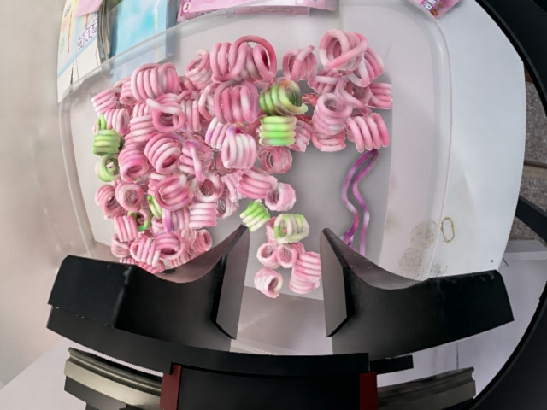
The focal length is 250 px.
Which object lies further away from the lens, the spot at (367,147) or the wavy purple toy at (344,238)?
The wavy purple toy at (344,238) is deeper.
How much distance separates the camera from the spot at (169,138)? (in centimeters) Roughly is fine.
Maybe 24 cm.
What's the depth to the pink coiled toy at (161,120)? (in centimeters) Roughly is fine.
About 23 cm from the camera.
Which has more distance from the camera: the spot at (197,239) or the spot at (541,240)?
My answer is the spot at (541,240).
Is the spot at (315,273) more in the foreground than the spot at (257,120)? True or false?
false
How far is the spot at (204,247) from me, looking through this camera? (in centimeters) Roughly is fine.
Estimated at 37 cm.
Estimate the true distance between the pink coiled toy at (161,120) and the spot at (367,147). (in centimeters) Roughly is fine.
It's about 21 cm.
